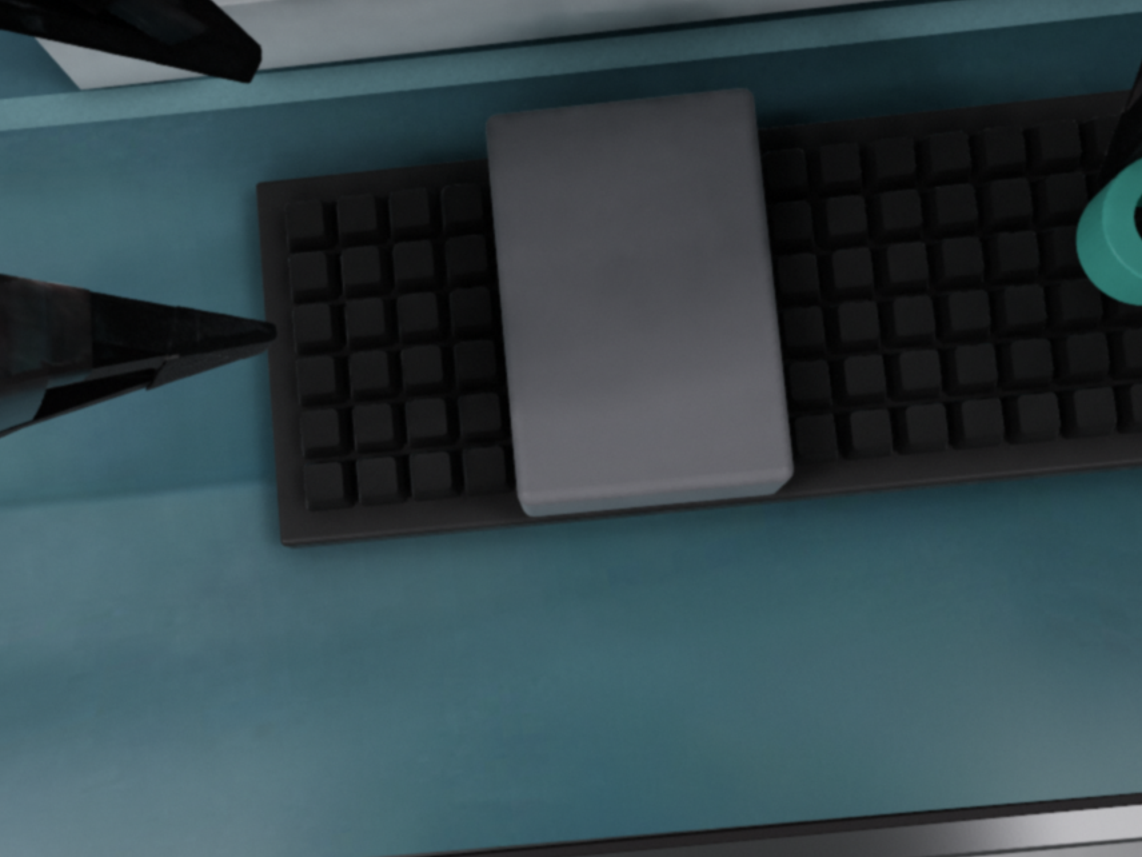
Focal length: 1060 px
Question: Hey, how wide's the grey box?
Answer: 8.7 cm

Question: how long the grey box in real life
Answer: 13.2 cm

